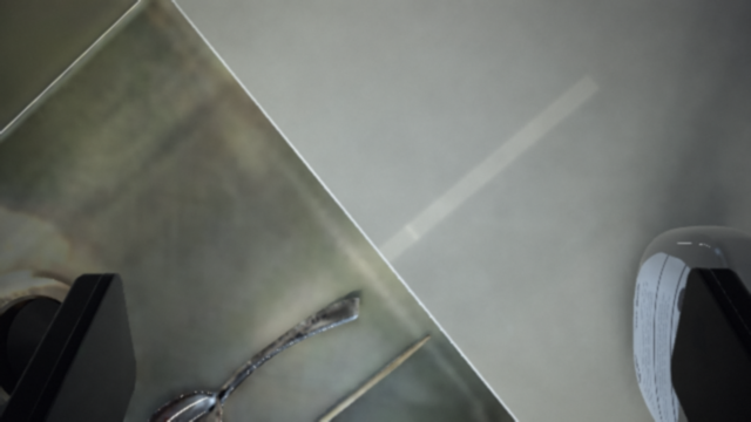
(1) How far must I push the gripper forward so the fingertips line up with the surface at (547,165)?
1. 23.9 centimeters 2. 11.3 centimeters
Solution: 1. 23.9 centimeters
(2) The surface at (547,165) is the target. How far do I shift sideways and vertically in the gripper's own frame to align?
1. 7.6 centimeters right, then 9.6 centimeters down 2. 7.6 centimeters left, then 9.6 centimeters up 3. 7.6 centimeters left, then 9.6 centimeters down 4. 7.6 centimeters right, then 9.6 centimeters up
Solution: 1. 7.6 centimeters right, then 9.6 centimeters down
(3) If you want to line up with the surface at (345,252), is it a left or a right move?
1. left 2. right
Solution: 1. left
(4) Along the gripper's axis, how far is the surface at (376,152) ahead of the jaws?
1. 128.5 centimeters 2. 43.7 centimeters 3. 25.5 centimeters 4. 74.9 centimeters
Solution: 3. 25.5 centimeters
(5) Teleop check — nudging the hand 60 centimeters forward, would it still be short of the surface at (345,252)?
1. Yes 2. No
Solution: 2. No
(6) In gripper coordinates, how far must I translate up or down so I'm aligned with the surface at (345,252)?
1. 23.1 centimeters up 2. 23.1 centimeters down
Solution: 2. 23.1 centimeters down
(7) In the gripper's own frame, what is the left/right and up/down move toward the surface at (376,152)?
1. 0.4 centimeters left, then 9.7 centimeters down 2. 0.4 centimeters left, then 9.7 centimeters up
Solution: 1. 0.4 centimeters left, then 9.7 centimeters down
